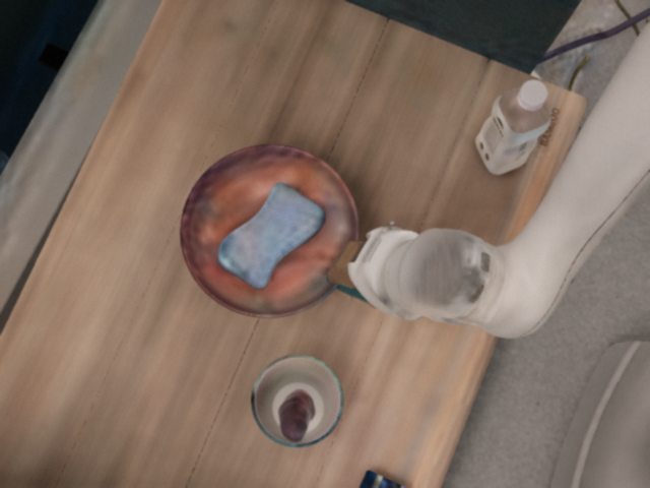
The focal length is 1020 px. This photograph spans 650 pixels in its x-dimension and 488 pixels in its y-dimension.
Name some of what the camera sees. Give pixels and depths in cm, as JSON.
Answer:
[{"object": "white water bottle", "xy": [516, 134], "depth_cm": 120.1}, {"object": "blue grey sponge", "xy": [276, 219], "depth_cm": 120.0}]

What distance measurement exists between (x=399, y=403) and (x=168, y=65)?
54.5cm

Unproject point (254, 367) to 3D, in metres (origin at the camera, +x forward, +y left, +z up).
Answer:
(1.287, 0.089, -0.156)

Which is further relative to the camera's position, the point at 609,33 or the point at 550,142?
the point at 609,33

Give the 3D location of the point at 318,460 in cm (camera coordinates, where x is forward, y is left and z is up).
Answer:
(126.3, 0.8, -26.7)

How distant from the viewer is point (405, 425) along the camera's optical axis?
4.182ft

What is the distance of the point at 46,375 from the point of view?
1280 millimetres

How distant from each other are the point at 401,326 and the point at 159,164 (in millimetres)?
382

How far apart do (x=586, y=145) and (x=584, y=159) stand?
1.1 cm

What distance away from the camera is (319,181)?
3.987 ft

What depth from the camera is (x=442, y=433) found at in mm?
1273

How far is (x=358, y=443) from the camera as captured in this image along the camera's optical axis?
4.161 feet

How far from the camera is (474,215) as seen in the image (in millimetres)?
1339

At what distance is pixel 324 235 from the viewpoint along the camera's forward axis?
3.989ft

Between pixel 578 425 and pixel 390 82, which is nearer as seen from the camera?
pixel 390 82

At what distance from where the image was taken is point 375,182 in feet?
4.418

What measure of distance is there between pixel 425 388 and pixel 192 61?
53.6 centimetres

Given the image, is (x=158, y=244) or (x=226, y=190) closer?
(x=226, y=190)
